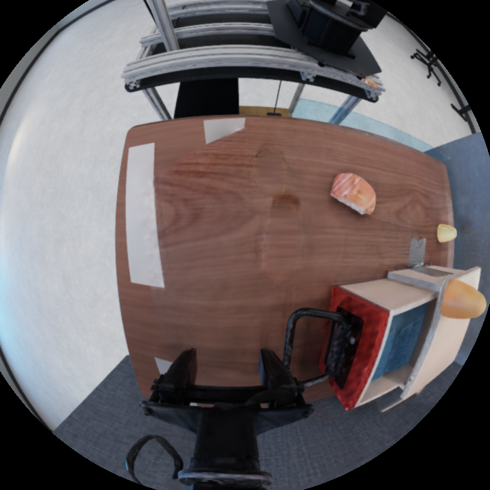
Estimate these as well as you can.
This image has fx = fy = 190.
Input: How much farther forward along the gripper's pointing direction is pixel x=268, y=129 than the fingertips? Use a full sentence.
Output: To be level with pixel x=268, y=129, the gripper must still advance 4.3 cm.
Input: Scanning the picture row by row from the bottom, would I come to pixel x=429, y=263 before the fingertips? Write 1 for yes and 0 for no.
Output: 0.
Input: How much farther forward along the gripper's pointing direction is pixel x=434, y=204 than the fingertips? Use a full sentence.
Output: To be level with pixel x=434, y=204, the gripper must still advance 3.5 cm.
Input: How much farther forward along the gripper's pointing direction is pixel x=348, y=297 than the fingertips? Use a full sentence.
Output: To be level with pixel x=348, y=297, the gripper must still advance 1.1 cm.
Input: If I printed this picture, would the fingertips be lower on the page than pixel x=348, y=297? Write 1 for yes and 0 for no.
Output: 1.
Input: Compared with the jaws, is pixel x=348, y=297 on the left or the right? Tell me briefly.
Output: To grasp pixel x=348, y=297, the jaws have to slide right.
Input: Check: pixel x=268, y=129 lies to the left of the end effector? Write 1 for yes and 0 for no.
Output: 0
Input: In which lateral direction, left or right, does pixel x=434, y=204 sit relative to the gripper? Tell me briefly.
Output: Pixel x=434, y=204 lies to the gripper's right.
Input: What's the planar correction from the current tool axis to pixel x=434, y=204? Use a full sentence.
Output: It's 34.3 cm to the right and 15.5 cm up in the gripper's frame.
